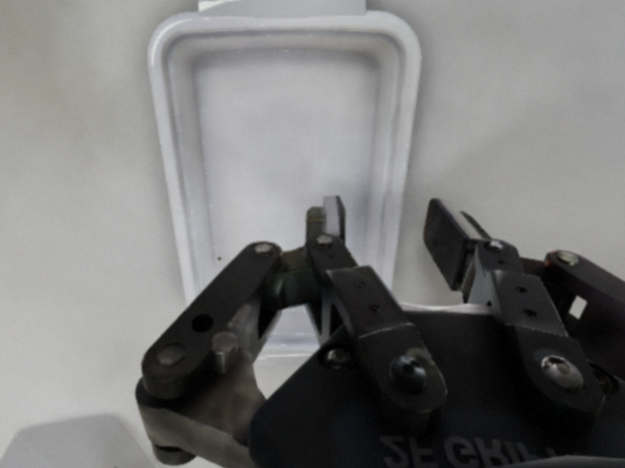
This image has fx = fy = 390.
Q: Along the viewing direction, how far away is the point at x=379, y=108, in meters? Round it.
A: 0.16 m
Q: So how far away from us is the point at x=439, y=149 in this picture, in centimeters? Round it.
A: 18 cm
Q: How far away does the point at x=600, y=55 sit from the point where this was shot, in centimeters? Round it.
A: 16 cm
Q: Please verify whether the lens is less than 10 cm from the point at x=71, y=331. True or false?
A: false
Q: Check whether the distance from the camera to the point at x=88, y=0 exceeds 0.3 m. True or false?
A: false
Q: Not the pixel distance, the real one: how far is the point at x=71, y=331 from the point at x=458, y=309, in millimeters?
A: 227 mm
